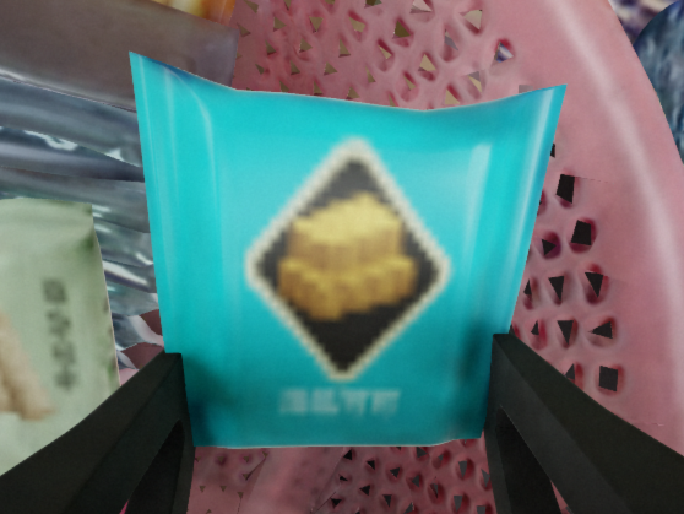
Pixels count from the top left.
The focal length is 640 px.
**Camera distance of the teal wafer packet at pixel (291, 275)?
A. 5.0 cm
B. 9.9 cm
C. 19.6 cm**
B

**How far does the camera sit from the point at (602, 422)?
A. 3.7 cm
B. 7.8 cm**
B

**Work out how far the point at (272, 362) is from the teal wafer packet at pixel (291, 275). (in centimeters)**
1.6 cm

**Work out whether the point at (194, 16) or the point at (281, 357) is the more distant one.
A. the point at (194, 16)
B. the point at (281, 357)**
A

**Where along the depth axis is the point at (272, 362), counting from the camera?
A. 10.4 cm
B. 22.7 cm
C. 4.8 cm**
A

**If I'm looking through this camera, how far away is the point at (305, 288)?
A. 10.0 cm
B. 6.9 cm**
A

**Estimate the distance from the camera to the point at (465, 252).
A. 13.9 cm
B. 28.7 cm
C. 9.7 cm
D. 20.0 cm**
C

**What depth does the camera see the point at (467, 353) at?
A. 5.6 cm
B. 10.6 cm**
B

